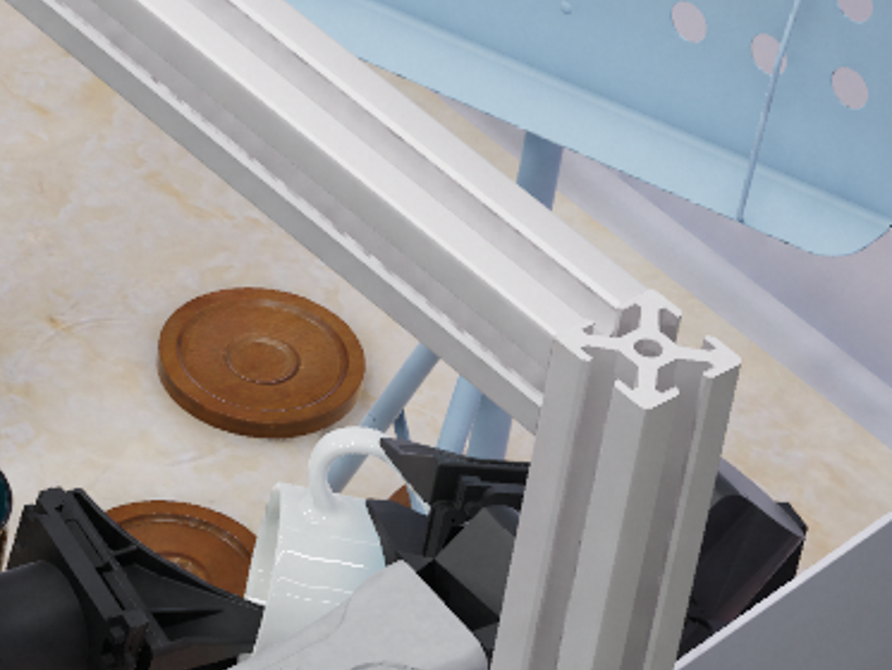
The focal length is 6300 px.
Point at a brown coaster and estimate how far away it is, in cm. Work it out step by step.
Location: (285, 388)
Opposite edges: (155, 362), (365, 362)
Size in pixels = 365 - 155 = 210 px
Real size: about 11.2 cm
Distance from the camera = focal length * real size / size in pixels = 6300 * 11.2 / 210 = 336.0 cm
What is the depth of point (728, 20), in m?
2.715
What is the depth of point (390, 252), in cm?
189.0
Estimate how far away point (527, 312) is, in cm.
183.3
